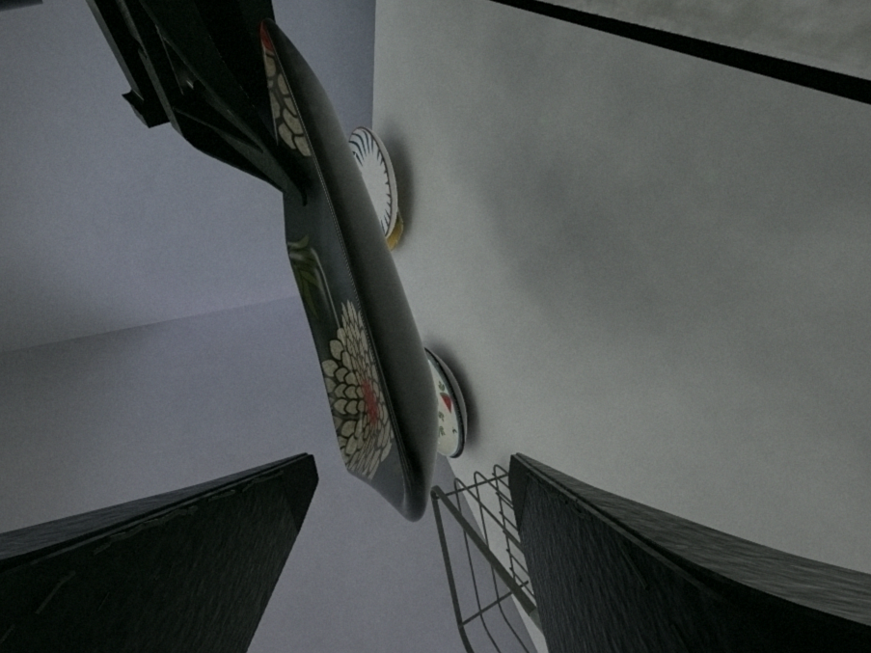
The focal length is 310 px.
Give me the in-plane correction for aiming the gripper at the wire dish rack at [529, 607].
1) 7.8 cm left, 25.7 cm up
2) 7.8 cm right, 25.7 cm down
3) 7.8 cm left, 25.7 cm down
4) 7.8 cm right, 25.7 cm up
=> 2)
What do the fingertips have to move, sideways, up/down and forward/back, to reach the surface at [814, 283]?
1) 19.4 cm left, 1.7 cm up, 8.1 cm forward
2) 19.4 cm right, 1.7 cm up, 8.1 cm forward
=> 2)
Is the black square plate seen at [335, 299] left or right of the robot hand?
1) right
2) left
=> 2)
The plate seen at [457, 393] sideways from the fingers: how far?
1) 3.2 cm right
2) 3.2 cm left
=> 1)
